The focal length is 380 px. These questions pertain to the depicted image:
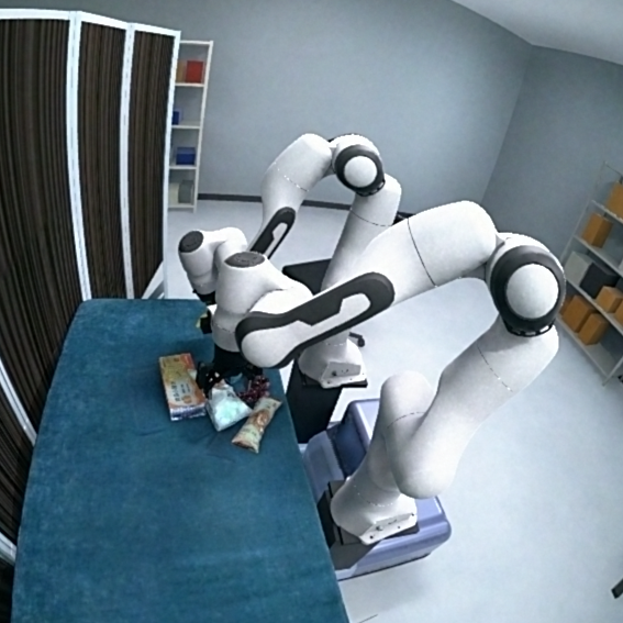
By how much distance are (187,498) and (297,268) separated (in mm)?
1651

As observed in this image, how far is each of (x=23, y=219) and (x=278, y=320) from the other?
862 mm

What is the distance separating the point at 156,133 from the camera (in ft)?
5.655

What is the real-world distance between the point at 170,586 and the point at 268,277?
0.650 metres

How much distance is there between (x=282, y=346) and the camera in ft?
1.796

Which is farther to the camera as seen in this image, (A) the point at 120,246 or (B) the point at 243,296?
(A) the point at 120,246

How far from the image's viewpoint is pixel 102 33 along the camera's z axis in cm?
93.2

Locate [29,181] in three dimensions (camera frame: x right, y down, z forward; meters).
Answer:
(-0.777, -0.382, 0.808)

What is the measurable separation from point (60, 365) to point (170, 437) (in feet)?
1.480

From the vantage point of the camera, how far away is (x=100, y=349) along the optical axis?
3.506 feet

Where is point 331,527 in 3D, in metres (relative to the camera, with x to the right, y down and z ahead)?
(0.053, 0.514, 0.798)

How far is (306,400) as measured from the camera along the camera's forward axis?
119.8 cm

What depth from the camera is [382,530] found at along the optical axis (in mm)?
779

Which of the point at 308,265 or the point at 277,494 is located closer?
the point at 277,494

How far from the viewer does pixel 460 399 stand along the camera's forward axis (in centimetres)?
52.9

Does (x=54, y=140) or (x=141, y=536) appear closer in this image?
(x=141, y=536)

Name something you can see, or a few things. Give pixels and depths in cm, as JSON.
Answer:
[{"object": "orange biscuit box", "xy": [176, 393], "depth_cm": 95.0}, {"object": "beige brown snack bag", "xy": [252, 432], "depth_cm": 93.2}, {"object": "white snack bag", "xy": [223, 402], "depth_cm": 96.3}]

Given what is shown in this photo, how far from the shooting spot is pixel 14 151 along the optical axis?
0.714 m
